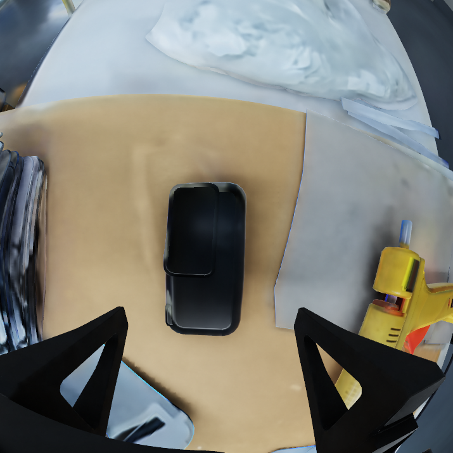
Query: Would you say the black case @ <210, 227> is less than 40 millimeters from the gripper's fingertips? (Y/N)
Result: N
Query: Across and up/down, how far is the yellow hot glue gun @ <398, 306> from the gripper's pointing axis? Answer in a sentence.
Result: Shift 154 millimeters to the right and 26 millimeters down.
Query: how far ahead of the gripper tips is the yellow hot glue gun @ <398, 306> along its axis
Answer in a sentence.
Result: I'd say 21 millimeters.
